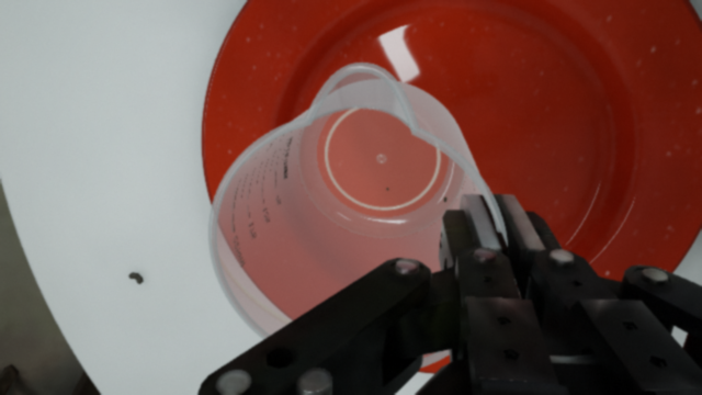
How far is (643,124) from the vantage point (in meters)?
0.26

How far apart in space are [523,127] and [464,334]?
7.96 inches

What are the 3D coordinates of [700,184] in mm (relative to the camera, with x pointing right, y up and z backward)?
(169, 6, -263)

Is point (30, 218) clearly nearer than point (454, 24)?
No

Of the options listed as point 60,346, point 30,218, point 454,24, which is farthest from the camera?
point 60,346

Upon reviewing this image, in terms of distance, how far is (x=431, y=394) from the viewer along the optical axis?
0.288 feet

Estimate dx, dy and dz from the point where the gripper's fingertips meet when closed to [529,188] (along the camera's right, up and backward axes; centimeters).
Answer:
(5.6, 1.3, -12.6)

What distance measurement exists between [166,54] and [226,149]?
6.7 centimetres

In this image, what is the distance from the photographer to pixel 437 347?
0.12 meters

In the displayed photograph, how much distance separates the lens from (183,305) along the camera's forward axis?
0.38m

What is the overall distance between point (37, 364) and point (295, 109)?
150.8 centimetres

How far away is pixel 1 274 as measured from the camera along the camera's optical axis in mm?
1342

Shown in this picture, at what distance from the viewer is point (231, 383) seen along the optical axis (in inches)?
3.42

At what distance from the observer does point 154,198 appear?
342 millimetres

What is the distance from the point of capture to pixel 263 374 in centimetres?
9.0

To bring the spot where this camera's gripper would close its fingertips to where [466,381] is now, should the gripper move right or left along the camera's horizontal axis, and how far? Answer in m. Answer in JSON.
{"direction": "left", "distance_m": 0.022}

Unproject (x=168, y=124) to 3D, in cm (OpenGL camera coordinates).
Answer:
(-10.8, 4.3, -31.9)

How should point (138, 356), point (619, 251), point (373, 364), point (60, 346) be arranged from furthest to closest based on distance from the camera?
1. point (60, 346)
2. point (138, 356)
3. point (619, 251)
4. point (373, 364)

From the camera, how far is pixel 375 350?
10.8 centimetres

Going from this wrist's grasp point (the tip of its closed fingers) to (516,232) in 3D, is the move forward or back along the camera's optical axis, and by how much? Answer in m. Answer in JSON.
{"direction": "back", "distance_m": 0.030}

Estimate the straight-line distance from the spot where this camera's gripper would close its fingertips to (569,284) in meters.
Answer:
0.06

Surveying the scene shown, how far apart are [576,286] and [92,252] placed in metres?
0.34

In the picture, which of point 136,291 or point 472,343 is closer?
point 472,343

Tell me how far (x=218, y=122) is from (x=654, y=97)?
0.21 metres

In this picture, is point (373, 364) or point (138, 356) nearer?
point (373, 364)

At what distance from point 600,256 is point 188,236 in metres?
0.25

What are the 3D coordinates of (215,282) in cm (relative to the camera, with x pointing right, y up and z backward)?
(-9.1, -5.7, -36.5)
